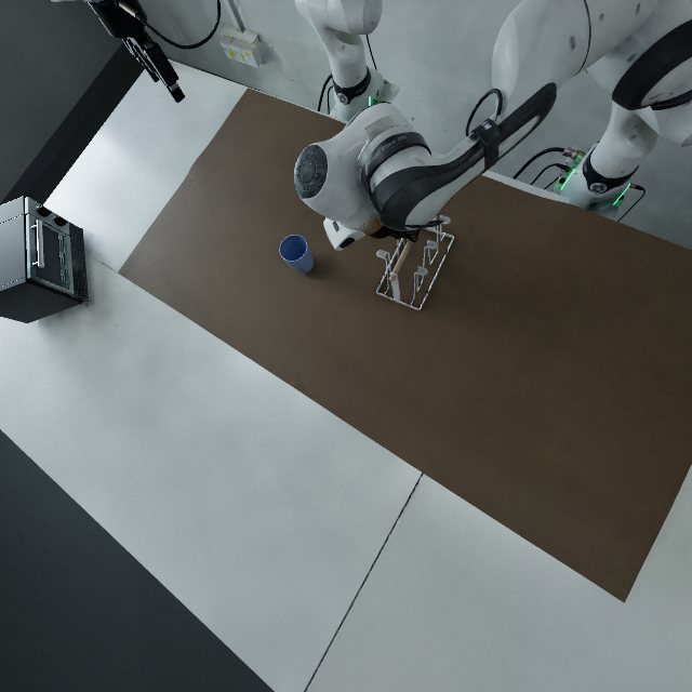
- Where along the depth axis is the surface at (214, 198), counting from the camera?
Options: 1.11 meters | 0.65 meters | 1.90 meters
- 1.11 meters
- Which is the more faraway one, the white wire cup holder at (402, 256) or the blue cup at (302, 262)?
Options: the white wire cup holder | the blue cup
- the blue cup
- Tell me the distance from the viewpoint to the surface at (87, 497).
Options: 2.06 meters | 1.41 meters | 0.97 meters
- 0.97 meters
